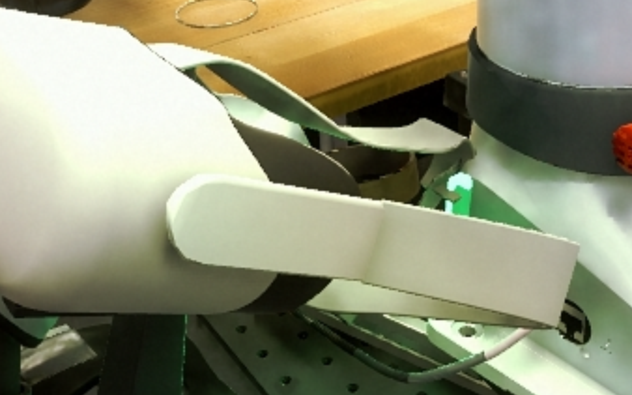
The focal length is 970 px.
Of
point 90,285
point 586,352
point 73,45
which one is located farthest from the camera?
point 586,352

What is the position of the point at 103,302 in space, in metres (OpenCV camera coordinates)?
(-0.073, 0.036, 0.335)

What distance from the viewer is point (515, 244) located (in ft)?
1.180

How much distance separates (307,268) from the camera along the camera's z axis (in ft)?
1.161

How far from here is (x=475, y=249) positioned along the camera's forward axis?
0.362 metres

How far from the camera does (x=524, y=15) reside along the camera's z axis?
1.330 ft

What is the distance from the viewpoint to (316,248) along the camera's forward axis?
0.354m

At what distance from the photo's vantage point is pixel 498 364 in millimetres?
456

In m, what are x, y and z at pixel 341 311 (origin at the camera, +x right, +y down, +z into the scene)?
(0.011, 0.050, 0.420)

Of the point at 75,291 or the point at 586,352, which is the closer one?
the point at 75,291

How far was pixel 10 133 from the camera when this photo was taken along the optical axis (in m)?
0.331

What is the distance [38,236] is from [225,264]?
2.44 inches

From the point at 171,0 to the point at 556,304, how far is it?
70.3 centimetres

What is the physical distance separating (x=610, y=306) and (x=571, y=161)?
6.4 cm

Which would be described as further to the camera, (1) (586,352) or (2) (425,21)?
(2) (425,21)

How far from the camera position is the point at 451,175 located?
0.467 m

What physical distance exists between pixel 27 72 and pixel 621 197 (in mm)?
244

